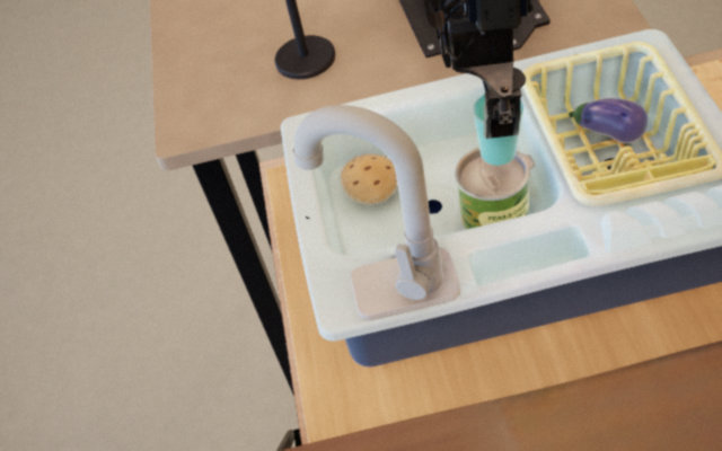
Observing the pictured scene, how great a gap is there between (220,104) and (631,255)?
54.6 centimetres

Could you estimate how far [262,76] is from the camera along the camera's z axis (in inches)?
40.87

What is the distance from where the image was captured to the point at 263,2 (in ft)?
3.73

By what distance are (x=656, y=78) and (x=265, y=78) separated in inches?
18.42

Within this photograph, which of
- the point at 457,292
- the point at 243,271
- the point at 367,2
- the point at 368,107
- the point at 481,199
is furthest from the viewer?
the point at 243,271

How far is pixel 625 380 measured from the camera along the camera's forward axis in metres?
0.59

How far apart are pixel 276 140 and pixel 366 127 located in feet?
1.47

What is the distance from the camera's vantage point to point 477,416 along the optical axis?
58.6 centimetres

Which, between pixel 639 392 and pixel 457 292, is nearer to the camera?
pixel 639 392

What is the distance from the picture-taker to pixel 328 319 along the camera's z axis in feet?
2.20

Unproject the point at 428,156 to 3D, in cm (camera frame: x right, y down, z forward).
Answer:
(6.8, -7.0, 84.9)

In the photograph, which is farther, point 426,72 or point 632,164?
point 426,72

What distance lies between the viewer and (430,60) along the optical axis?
3.312 feet

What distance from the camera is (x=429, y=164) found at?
2.763ft

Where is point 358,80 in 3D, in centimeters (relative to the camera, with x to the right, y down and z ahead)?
(-0.3, -17.3, 100.6)

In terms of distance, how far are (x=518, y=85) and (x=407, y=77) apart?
38.2 cm

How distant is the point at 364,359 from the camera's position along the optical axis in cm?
70.8
